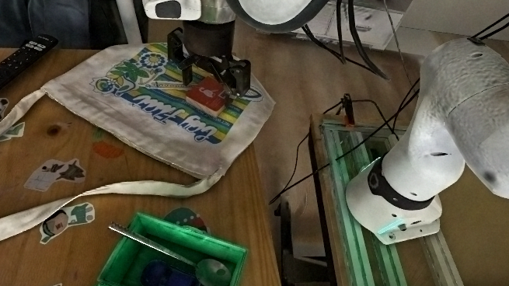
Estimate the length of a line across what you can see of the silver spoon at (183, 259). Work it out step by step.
Actual span ≈ 16.2 cm
Endpoints: (110, 223), (229, 282)
Span in pixels = √((229 - 110)² + (282 - 223)²) = 133 px
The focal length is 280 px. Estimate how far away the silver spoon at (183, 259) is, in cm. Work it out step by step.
Depth = focal length × actual span / span in pixels = 280 × 16.2 / 133 = 34.1 cm
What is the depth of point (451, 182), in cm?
46.5
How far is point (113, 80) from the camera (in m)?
0.518
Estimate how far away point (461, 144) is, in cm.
38.1
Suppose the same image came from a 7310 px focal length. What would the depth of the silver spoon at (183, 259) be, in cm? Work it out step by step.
Depth = focal length × actual span / span in pixels = 7310 × 16.2 / 133 = 890.4 cm
